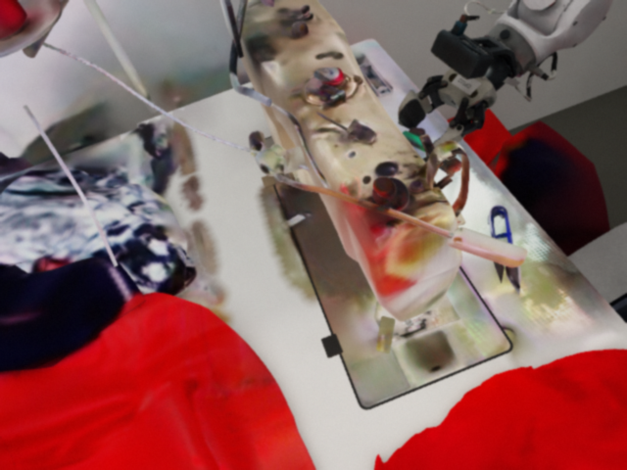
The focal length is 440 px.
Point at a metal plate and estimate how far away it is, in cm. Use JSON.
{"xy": [433, 358], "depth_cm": 48.0}
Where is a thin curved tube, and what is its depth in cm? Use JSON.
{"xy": [280, 162], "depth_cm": 43.2}
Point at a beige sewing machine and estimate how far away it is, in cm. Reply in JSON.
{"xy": [374, 282], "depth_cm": 36.3}
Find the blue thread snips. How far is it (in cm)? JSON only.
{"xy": [495, 211], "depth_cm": 57.1}
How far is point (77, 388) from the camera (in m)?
0.50
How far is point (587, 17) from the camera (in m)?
0.54
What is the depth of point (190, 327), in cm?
51.7
